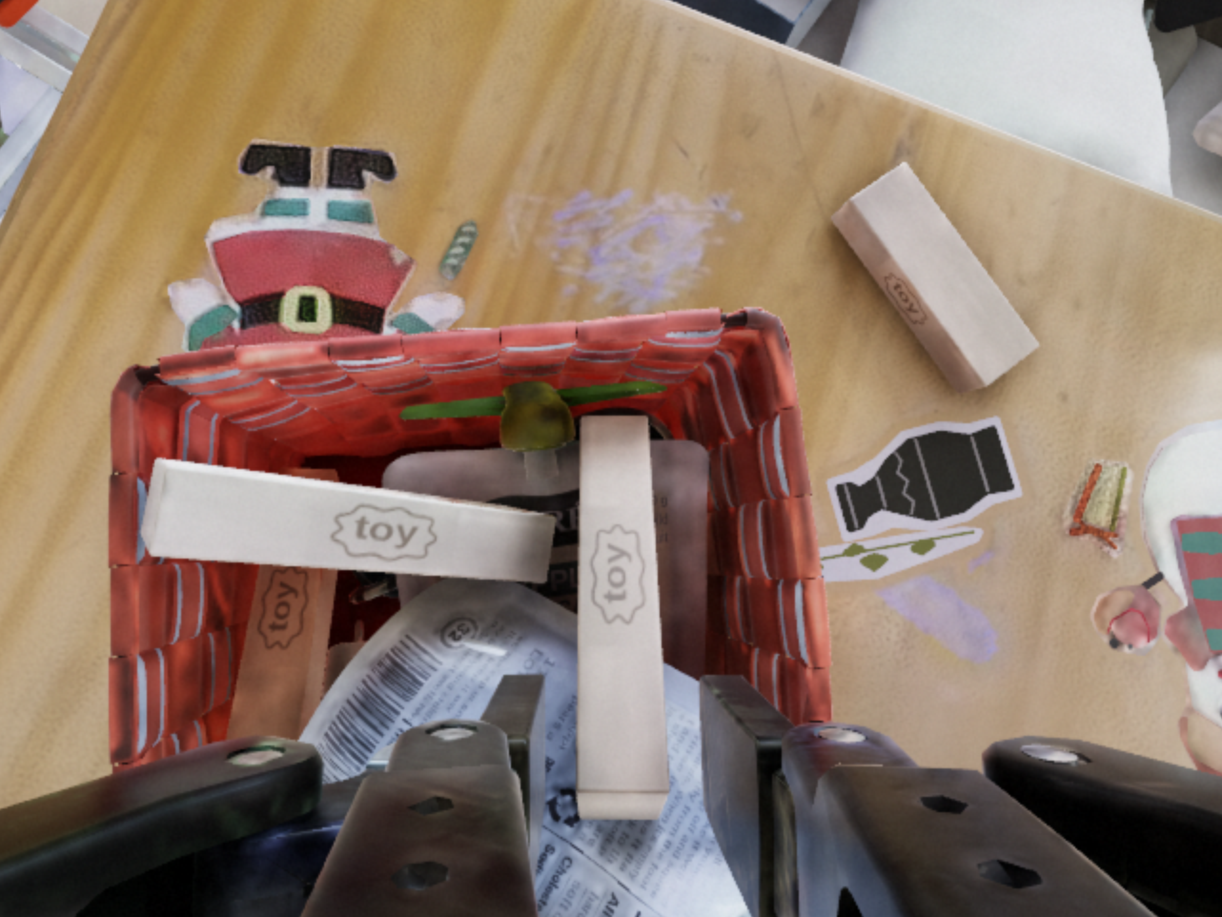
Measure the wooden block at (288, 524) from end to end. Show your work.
True size: about 7.5 cm
Edge pixels: (145, 505), (548, 560)
Apparent size = sqrt((548 - 145)^2 + (560 - 505)^2) = 407 px
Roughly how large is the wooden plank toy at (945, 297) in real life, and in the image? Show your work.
True size: about 7.5 cm
Edge pixels: (865, 187), (1002, 374)
Apparent size = sqrt((1002 - 865)^2 + (374 - 187)^2) = 232 px
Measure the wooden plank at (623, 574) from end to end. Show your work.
True size: about 7.6 cm
Edge pixels: (623, 415), (623, 819)
Apparent size = 819 - 415 = 404 px
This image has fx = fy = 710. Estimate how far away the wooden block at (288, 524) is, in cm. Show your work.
Distance from the camera = focal length * true size / apparent size = 710 * 7.5 / 407 = 13.1 cm
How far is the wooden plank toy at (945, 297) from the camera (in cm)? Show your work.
Distance from the camera = focal length * true size / apparent size = 710 * 7.5 / 232 = 23.0 cm
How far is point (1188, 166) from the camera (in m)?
0.86
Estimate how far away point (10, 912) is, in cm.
4.7
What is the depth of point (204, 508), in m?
0.12
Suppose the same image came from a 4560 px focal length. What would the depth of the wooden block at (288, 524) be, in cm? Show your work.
Distance from the camera = focal length * true size / apparent size = 4560 * 7.5 / 407 = 84.0 cm
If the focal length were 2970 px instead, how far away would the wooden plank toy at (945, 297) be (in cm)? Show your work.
Distance from the camera = focal length * true size / apparent size = 2970 * 7.5 / 232 = 96.0 cm
